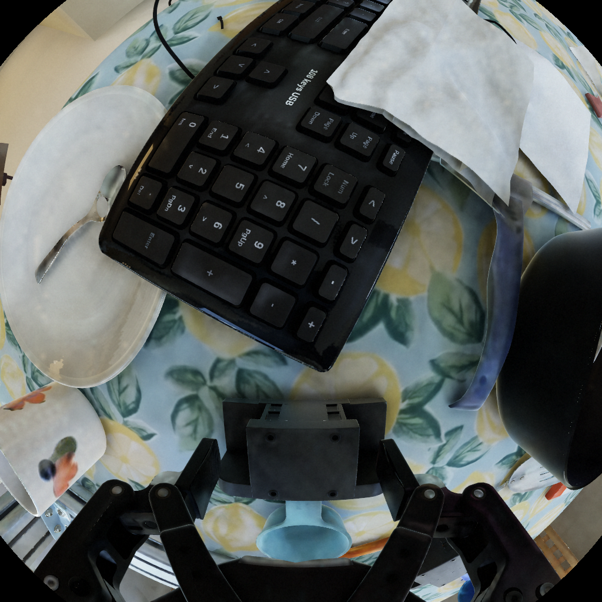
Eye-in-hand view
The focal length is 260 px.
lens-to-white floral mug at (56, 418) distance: 0.119 m.
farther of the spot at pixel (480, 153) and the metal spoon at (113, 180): The metal spoon at (113, 180).
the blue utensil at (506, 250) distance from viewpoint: 0.114 m.
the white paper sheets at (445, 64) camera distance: 0.089 m.
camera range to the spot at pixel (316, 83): 0.101 m.
